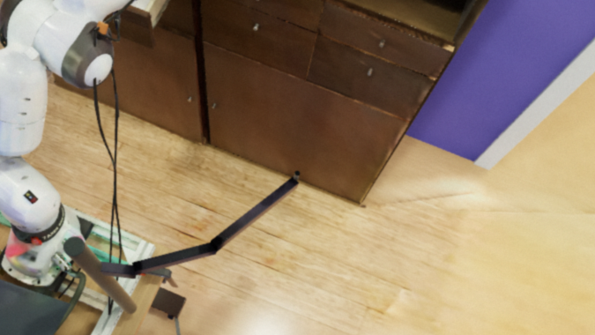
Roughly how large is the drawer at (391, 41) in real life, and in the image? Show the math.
True span ≈ 34.8 cm
Edges: (321, 14), (445, 63)
Span in the image = √((445 − 321)² + (63 − 14)²) = 133 px
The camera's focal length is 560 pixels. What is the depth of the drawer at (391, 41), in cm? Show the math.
Depth = focal length × true span / span in the image = 560 × 34.8 / 133 = 146.5 cm
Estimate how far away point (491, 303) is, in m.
2.348
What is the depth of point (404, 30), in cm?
140.8
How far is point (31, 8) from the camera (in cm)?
97.0
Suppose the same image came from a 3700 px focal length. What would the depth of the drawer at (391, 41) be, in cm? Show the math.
Depth = focal length × true span / span in the image = 3700 × 34.8 / 133 = 968.1 cm
